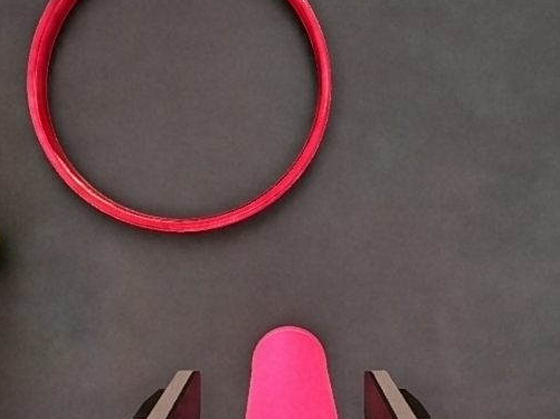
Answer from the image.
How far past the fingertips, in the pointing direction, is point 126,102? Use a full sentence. Along where the gripper points, the separation between its tips and point 126,102 is 0.9 inches.
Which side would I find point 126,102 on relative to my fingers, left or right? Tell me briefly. To reach point 126,102, the hand has to go left.
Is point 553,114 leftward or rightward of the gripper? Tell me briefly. Point 553,114 lies to the gripper's right.
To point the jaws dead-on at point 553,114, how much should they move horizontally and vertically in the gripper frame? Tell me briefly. You'd move 4.9 inches to the right and 4.4 inches up.
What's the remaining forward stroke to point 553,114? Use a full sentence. The gripper's remaining advance to be level with point 553,114 is 0.9 inches.
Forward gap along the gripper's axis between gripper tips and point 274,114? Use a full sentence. Looking down the gripper's axis, the fingertips are behind point 274,114 by 0.9 inches.
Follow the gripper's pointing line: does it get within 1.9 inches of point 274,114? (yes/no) no
